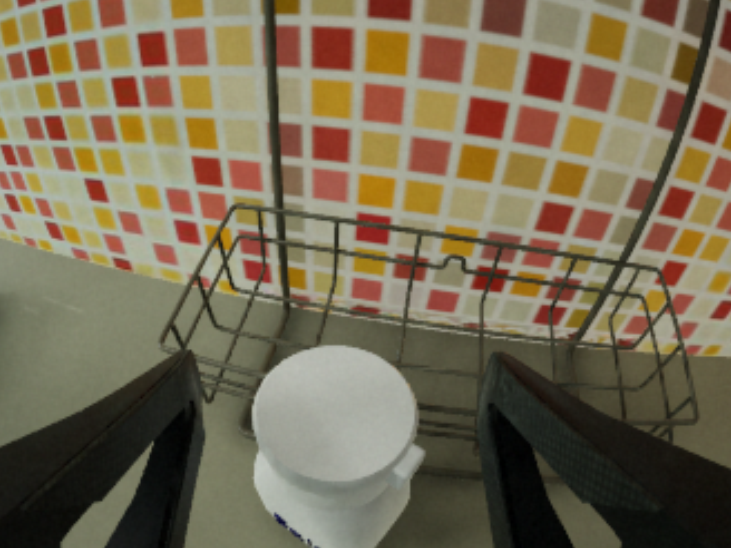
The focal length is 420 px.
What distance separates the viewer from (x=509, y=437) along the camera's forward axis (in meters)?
0.085

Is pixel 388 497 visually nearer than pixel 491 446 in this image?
No

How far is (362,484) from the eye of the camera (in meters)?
0.093

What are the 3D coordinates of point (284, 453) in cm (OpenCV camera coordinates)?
(-1.9, 4.5, 9.6)

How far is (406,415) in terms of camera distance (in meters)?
0.107

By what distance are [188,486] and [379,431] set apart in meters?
0.049

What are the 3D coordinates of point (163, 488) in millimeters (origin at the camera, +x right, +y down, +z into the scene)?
(-41, 46, 72)

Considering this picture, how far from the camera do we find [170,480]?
7.4cm

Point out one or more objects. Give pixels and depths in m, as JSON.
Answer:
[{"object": "white salt bottle", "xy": [368, 522], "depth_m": 0.119}]

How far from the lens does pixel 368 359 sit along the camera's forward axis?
4.69 inches

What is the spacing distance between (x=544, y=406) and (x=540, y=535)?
0.032m

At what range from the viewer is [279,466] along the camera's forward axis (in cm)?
9.4

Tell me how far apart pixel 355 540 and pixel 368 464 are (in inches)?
2.03

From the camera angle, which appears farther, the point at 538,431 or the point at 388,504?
the point at 388,504

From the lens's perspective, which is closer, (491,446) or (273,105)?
(491,446)

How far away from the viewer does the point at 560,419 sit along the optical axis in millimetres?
61

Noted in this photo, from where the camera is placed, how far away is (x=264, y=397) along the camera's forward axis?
4.21 inches

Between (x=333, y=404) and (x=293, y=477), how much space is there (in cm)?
2.3
